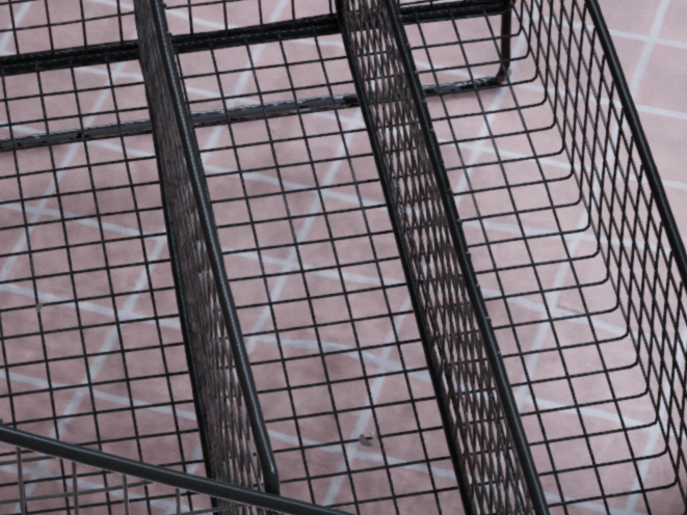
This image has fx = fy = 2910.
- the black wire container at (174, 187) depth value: 89.5 cm
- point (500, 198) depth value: 105.3 cm
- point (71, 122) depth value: 108.4 cm
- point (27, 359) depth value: 99.7 cm
